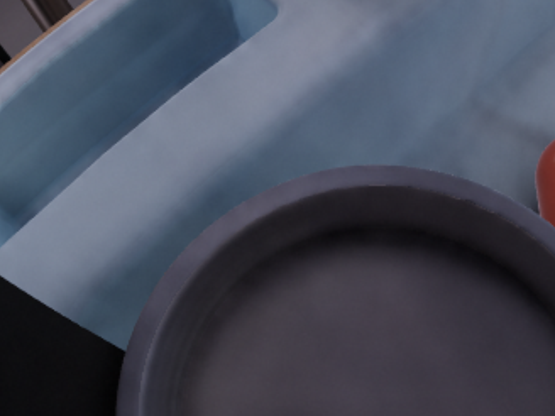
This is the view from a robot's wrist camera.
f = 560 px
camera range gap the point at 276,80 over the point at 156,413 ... 47 millimeters
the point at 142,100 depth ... 163 millimeters
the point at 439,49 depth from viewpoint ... 132 millimeters
